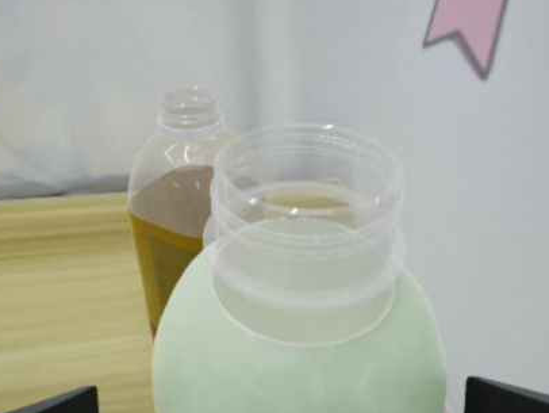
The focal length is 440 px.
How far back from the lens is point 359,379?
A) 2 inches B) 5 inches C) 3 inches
C) 3 inches
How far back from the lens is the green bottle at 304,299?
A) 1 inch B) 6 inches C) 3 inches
C) 3 inches
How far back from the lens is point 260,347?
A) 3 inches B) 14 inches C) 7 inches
A) 3 inches
